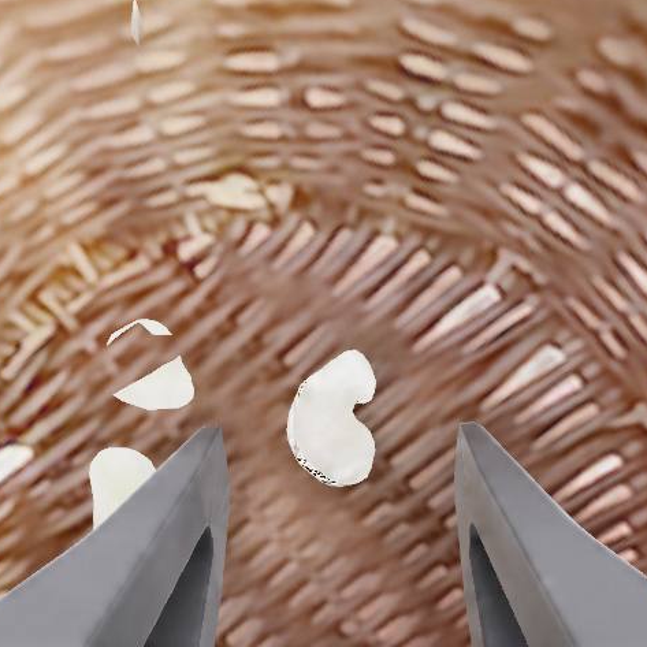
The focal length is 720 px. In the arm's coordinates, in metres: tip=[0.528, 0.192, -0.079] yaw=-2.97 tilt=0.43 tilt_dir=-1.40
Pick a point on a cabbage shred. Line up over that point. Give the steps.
Cabbage shred: pixel (309, 424)
Where the gripper would land: (342, 426)
Gap right in the picture ~ -0.006 m
Gap up in the picture ~ 0.000 m
Picture right, in the arm's axes = (cos(yaw), sin(yaw)) = (cos(-2.97), sin(-2.97)) = (-0.985, -0.171)
Picture up, in the arm's axes = (-sin(yaw), cos(yaw)) = (0.171, -0.985)
Move = gap right * picture right + gap up * picture up = -0.006 * (-0.985, -0.171) + 0.000 * (0.171, -0.985) = (0.006, 0.001) m
Target = tip + move = (0.528, 0.192) + (0.006, 0.001) = (0.534, 0.193) m
Distance to move = sqrt(0.006**2 + 0.001**2) = 0.006 m
Lined up before moving (within 0.02 m)? 0.006 < 0.02, so yes
